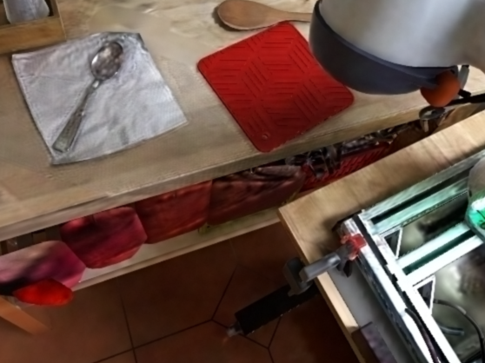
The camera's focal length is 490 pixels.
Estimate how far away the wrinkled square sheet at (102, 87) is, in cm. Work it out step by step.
True size ≈ 18.6 cm
Endpoints: (32, 116), (156, 66)
Size in the image = √((156 - 32)² + (116 - 66)²) = 134 px
Distance from the camera = focal length × true size / size in the image = 490 × 18.6 / 134 = 68.0 cm
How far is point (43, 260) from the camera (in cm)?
77.0
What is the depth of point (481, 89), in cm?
80.5
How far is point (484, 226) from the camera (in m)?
0.68
